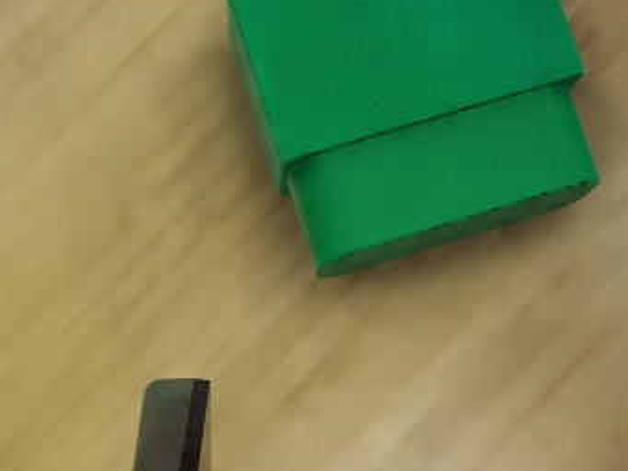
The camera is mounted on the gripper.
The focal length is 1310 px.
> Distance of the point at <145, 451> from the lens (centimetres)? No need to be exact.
14
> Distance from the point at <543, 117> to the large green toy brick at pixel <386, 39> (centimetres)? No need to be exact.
3
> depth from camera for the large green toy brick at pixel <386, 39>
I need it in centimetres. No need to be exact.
26
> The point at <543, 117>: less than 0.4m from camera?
Yes
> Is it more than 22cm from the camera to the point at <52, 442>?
Yes
